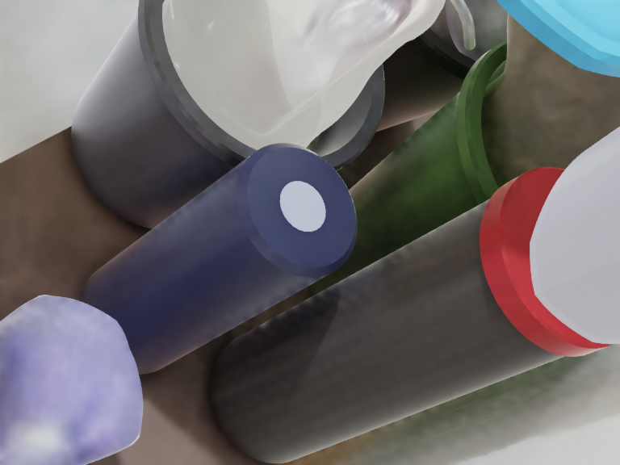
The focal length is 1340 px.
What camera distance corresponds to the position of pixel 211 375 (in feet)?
2.81

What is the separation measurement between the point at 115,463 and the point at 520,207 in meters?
0.31

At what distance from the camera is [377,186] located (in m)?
0.85

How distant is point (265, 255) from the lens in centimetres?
66.7

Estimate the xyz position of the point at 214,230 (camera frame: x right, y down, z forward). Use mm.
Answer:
(-49, -1, 687)

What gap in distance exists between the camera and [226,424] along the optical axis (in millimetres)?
841

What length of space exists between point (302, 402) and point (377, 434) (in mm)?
144

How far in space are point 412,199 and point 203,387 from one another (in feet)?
0.60

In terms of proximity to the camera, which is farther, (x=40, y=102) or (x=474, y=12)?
(x=40, y=102)

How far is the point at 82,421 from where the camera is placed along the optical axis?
0.69 metres

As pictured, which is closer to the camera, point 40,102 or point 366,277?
point 366,277

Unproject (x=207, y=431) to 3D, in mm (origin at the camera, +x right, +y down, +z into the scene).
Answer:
(-65, 125, 842)

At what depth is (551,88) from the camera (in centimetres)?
74.4

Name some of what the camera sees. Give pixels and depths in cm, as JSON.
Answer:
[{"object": "dark blue canister", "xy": [203, 274], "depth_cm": 70.5}, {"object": "tall canister", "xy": [423, 354], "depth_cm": 69.1}]

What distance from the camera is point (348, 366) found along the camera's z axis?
735 mm

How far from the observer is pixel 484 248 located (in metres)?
0.64

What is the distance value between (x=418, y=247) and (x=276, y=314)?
0.22 metres

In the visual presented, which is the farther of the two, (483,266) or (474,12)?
(474,12)
